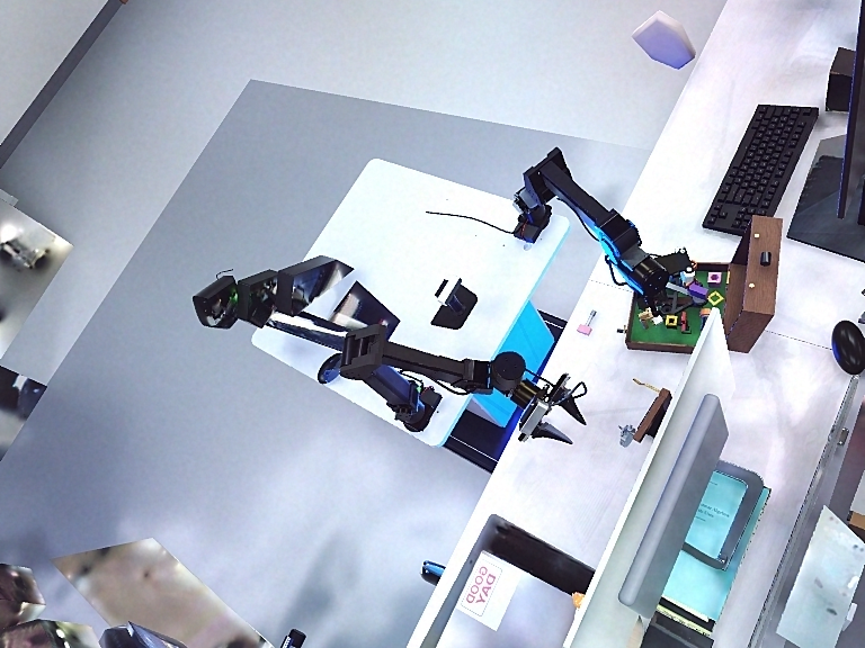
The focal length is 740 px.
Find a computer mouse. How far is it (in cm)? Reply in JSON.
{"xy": [841, 333], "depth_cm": 148.3}
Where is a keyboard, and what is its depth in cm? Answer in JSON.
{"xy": [748, 172], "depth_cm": 172.9}
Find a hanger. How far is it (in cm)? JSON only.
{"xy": [650, 421], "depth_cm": 137.5}
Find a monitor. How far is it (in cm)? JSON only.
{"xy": [647, 533], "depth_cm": 113.9}
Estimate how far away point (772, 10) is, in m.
1.938
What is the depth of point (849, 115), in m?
1.110
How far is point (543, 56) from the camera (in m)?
3.225
